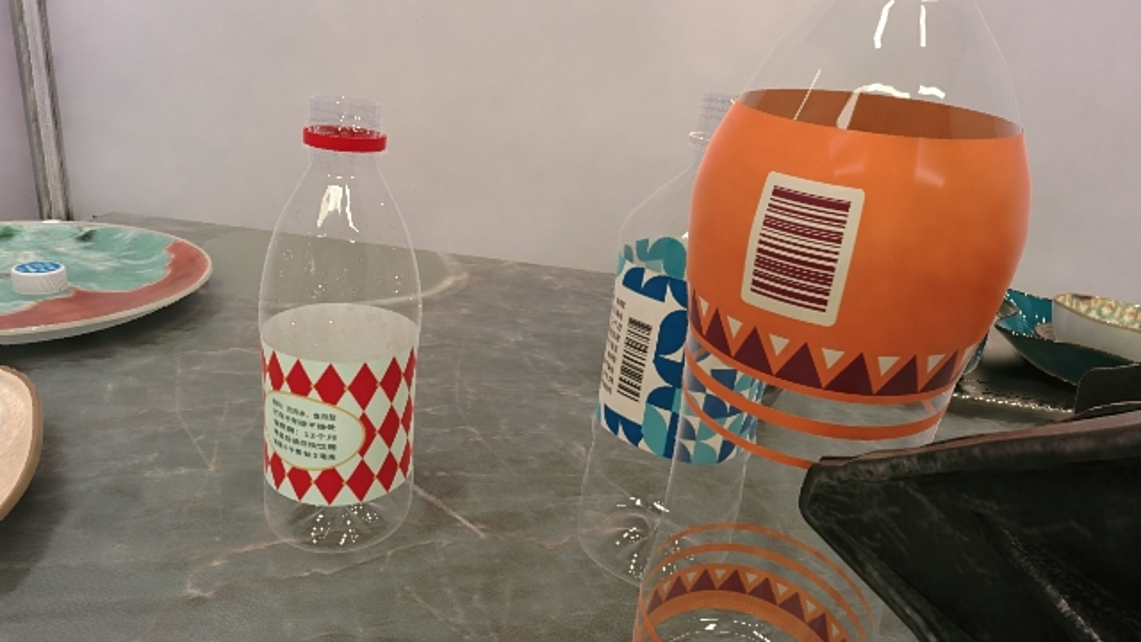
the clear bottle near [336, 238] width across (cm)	5.7
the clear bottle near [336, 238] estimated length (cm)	16.9
